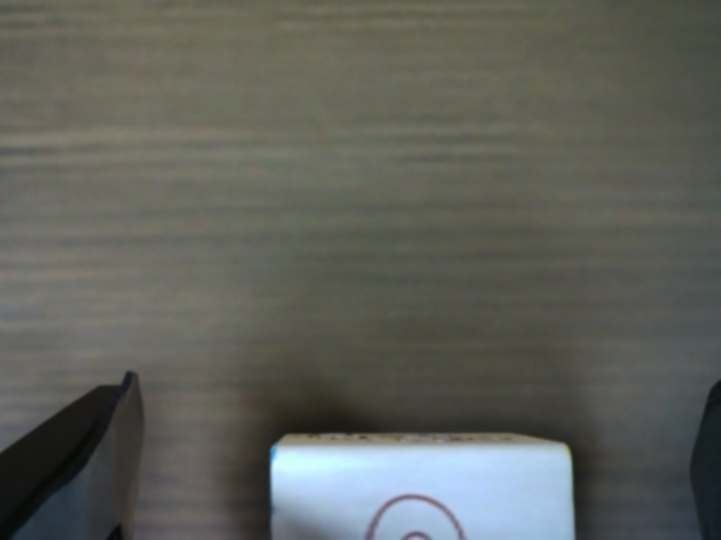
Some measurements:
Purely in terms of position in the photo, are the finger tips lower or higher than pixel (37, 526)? higher
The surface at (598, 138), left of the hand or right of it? right
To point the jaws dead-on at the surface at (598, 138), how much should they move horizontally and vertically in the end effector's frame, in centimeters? right 2.8cm, then up 1.9cm
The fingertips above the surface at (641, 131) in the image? nope
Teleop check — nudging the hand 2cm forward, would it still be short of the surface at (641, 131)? yep
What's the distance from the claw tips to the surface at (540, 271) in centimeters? 3.3cm
